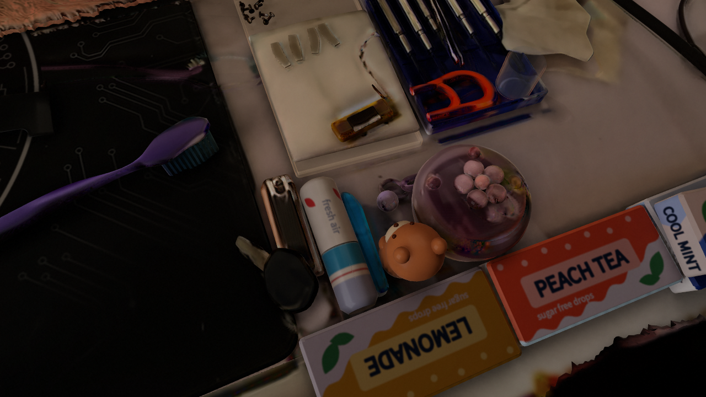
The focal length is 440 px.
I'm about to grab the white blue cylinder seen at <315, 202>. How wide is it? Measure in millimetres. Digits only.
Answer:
17
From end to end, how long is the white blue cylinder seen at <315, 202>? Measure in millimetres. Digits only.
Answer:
62
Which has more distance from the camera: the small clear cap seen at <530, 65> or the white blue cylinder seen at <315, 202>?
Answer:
small clear cap
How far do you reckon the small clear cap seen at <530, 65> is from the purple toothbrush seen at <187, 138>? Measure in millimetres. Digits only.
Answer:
178
